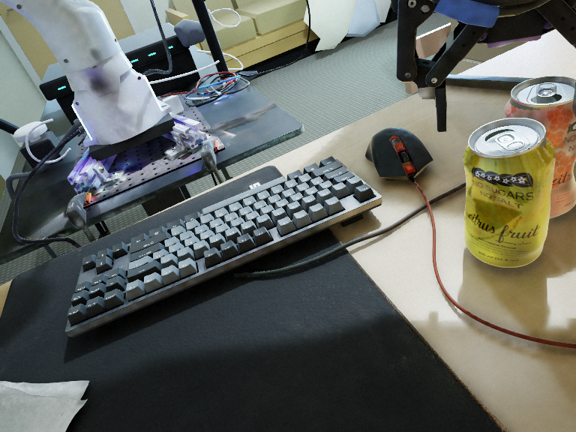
Q: Please estimate how far the keyboard cable located at column 308, row 262 lies from the yellow soda can located at column 505, row 221.
(A) 18.8 cm (B) 6.3 cm (C) 10.9 cm (D) 32.6 cm
A: A
Q: Is the keyboard cable located at column 308, row 262 nearer than 24 cm to the camera or not?
(A) Yes (B) No
A: B
Q: Pick the nearer of the surface at column 219, row 50 and the yellow soda can located at column 505, row 221.
(A) the yellow soda can located at column 505, row 221 (B) the surface at column 219, row 50
A: A
Q: Guess how far the black mouse located at column 393, row 156 is from the lens.
(A) 51.9 cm (B) 34.8 cm (C) 23.3 cm (D) 15.6 cm
A: A
Q: Which one is deeper in the image, the surface at column 325, row 383 or the surface at column 334, row 308?
(A) the surface at column 334, row 308 (B) the surface at column 325, row 383
A: A
Q: Checking: how far is the mouse cable located at column 574, row 346 from my camera right now?
(A) 52.7 cm (B) 29.0 cm
A: B
Q: So how far is the mouse cable located at column 574, row 346 from the surface at column 487, row 316?
(A) 12.5 cm (B) 6.2 cm
A: B
Q: Pick the nearer of the surface at column 362, row 375 and the surface at column 521, row 415.
(A) the surface at column 521, row 415 (B) the surface at column 362, row 375
A: A
